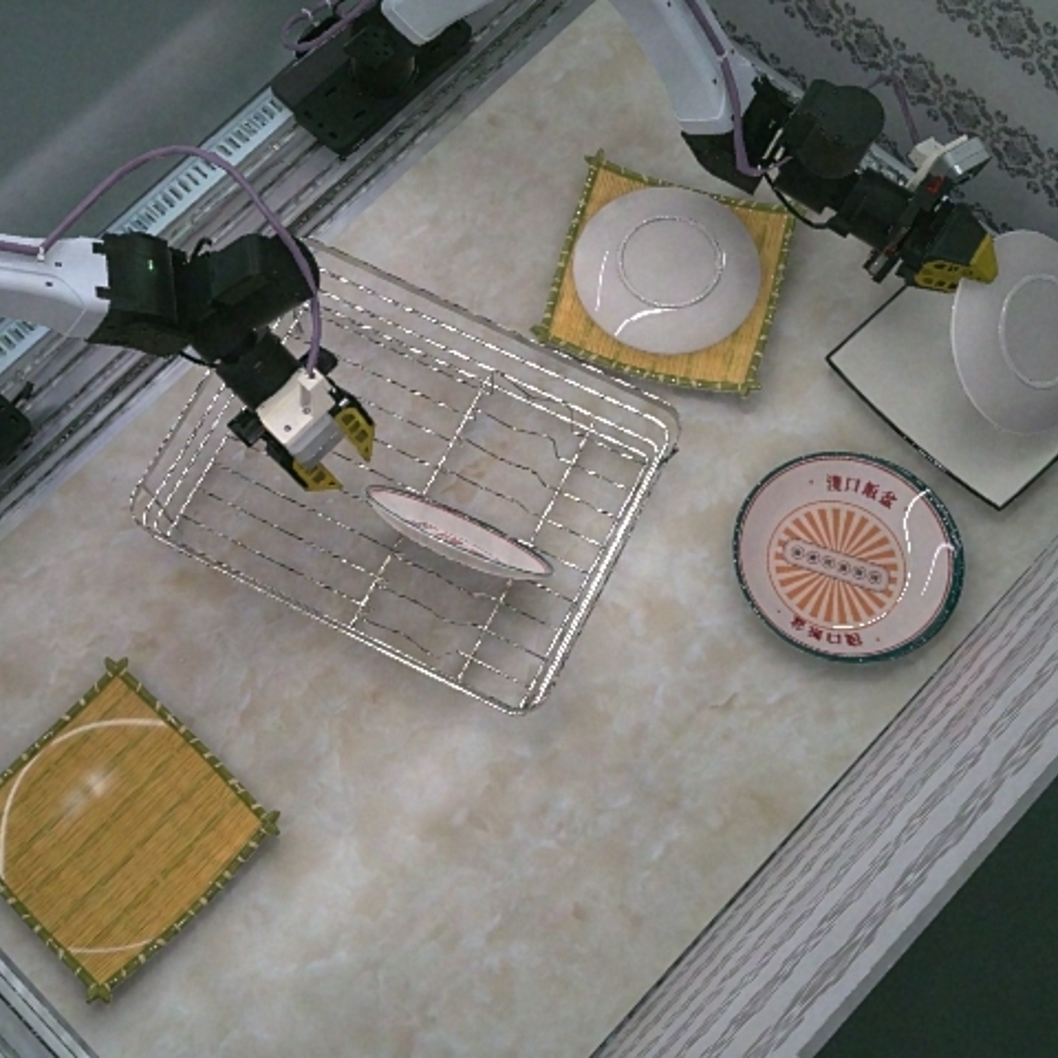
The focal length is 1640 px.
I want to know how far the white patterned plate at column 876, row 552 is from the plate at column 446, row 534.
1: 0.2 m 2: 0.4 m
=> 2
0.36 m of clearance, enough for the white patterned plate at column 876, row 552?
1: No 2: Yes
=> 2
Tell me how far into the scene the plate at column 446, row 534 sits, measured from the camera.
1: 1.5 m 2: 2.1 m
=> 1
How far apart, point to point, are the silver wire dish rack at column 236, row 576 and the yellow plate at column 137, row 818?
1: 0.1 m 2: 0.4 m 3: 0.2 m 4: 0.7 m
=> 3
